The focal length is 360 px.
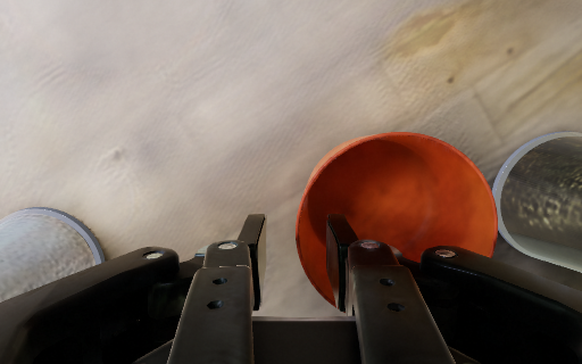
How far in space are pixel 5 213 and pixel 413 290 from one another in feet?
0.686

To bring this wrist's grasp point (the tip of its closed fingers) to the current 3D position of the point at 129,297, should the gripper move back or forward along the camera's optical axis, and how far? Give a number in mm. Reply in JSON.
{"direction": "back", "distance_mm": 51}

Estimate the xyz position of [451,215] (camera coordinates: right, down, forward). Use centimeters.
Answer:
(7.1, 1.5, 16.0)

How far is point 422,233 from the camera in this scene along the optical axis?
0.585 ft

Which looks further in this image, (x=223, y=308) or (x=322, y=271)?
(x=322, y=271)

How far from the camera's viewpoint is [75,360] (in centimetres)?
7.5

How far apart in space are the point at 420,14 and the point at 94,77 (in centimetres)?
15.6

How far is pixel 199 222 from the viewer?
18.5 cm

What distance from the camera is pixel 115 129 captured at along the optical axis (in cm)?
17.8

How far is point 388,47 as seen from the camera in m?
0.168

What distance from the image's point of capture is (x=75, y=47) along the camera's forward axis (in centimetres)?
17.1

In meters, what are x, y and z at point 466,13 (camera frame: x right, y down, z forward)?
(0.080, -0.077, 0.164)

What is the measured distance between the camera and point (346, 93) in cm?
17.2

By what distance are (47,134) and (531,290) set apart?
0.205 m

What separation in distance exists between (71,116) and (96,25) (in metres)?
0.045

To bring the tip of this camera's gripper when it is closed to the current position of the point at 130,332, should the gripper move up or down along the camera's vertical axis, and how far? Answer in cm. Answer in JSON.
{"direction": "down", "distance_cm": 1.7}

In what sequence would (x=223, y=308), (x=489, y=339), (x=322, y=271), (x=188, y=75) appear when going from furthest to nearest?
1. (x=188, y=75)
2. (x=322, y=271)
3. (x=489, y=339)
4. (x=223, y=308)

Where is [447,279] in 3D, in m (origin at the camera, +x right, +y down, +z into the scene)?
(0.038, 0.023, 0.087)

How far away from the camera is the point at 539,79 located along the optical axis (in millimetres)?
168

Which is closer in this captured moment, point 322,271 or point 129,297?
point 129,297

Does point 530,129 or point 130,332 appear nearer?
point 130,332

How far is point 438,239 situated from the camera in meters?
0.166

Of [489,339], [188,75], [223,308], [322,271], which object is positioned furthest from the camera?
[188,75]

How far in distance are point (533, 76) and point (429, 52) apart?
50 millimetres

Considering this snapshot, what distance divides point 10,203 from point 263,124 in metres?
0.137

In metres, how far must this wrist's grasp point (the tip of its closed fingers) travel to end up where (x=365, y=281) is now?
0.077

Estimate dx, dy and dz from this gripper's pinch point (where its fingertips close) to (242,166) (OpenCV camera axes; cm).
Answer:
(-2.6, -3.0, 3.5)
